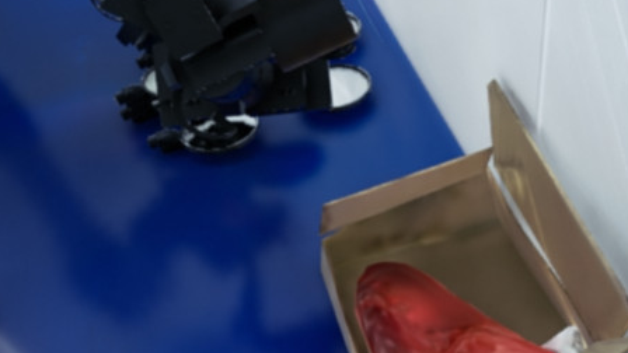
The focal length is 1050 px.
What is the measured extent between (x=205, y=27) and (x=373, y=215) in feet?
0.776

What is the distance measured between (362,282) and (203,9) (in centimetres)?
24.7

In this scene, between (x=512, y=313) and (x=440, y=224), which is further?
(x=440, y=224)

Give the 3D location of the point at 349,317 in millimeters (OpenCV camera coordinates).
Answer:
(28, 112, 838)

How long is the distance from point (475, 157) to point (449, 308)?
11.6cm

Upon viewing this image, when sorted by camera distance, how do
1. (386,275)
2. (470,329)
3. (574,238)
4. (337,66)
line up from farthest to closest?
1. (337,66)
2. (386,275)
3. (470,329)
4. (574,238)

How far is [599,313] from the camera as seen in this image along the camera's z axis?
670 millimetres

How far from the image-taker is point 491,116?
838 mm

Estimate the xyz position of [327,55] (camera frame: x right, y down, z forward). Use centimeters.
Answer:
(1.0, -8.7, 76.2)

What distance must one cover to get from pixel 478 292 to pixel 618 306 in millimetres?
212

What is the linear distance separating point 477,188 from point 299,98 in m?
0.169

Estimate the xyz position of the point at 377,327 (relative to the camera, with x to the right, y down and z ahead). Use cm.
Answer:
(4.6, 10.8, 75.0)

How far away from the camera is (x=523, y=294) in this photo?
82.6 cm

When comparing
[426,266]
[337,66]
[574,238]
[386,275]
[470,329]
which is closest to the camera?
[574,238]

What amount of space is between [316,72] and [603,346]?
0.334m

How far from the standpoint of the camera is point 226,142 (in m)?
1.031

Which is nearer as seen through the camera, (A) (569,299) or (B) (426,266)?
(A) (569,299)

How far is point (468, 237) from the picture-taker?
888 mm

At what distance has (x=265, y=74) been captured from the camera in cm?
80.3

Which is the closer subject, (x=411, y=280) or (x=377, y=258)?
(x=411, y=280)

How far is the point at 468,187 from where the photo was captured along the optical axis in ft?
2.861

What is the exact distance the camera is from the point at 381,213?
86.1 cm

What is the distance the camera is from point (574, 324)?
2.477ft
